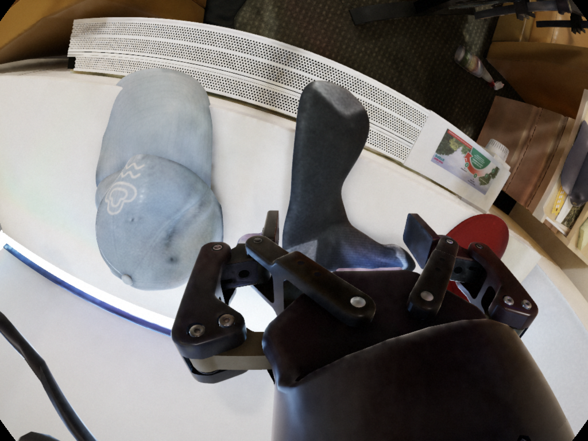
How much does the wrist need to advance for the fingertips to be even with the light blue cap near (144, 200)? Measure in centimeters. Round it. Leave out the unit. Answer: 4
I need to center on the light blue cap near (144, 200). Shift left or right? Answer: left
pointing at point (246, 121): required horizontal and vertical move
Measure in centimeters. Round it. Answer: 8 left / 6 up
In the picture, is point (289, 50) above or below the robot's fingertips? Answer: above
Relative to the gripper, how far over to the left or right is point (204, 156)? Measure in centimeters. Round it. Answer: 13 left
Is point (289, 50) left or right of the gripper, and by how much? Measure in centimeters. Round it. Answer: 4 left
